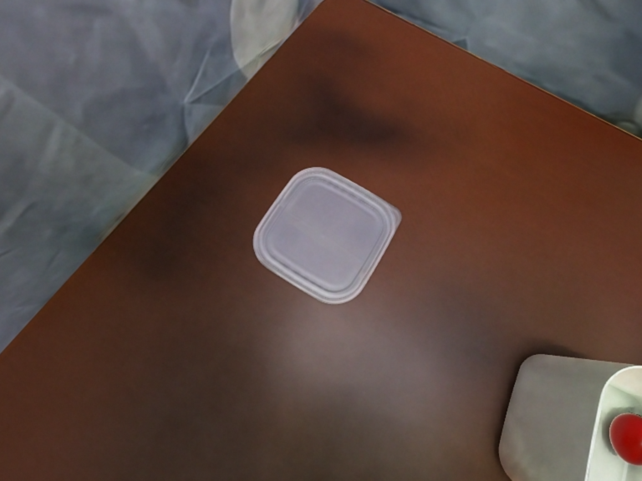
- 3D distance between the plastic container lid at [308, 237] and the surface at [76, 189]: 20.2 cm
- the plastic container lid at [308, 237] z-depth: 29.0 cm
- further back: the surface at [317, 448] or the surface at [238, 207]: the surface at [238, 207]
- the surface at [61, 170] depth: 25.0 cm
